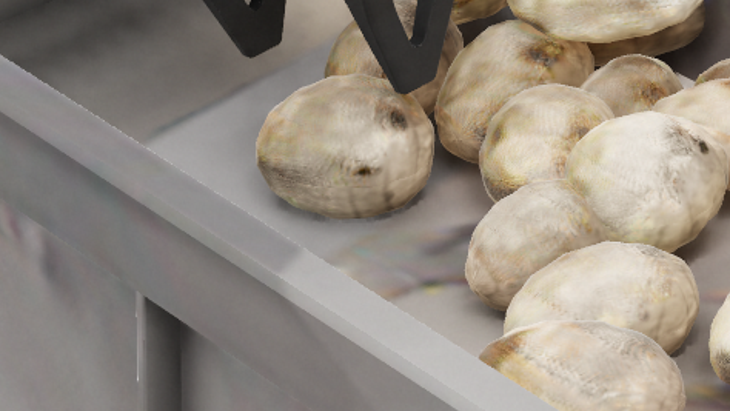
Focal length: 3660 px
1. Any idea how far the root vegetable at pixel (348, 174) is from the surface at (63, 77)? I need it in m.
0.138
2. What's the distance to the surface at (687, 339) from the camera position? I need it in m.
1.102
3. Is the surface at (165, 203) or is the surface at (492, 251) the farther one from the camera?
surface at (492, 251)
4. whats closer to the camera the root vegetable at pixel (348, 174) or the surface at (485, 396)
surface at (485, 396)
5. Can you measure the surface at (492, 251) to the surface at (165, 203)? I need it in m.
0.339
6. Tell me the distance between the camera and the surface at (63, 77). I need it in m.
1.233
7. Guess how far the surface at (465, 168) is from the lens. I need it in m.
1.183
8. How far away from the viewer does the surface at (193, 268) sit? I need it in m.
0.767
